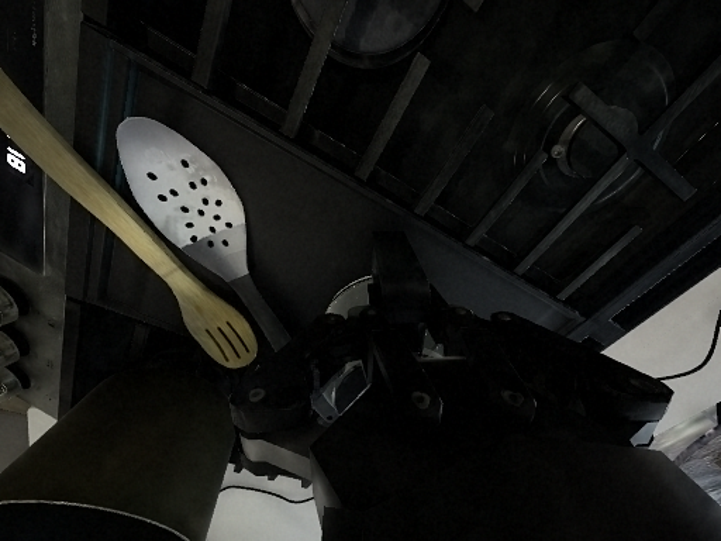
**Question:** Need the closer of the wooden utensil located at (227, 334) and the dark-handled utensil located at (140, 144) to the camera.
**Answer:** the dark-handled utensil

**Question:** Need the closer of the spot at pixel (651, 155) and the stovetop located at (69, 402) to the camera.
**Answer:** the spot at pixel (651, 155)

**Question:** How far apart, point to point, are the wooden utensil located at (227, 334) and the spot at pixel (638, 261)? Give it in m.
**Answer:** around 0.422 m

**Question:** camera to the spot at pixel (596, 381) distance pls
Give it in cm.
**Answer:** around 8.3 cm

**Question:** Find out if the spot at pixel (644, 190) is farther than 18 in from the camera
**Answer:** no

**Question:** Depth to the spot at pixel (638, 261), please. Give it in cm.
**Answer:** around 26.7 cm

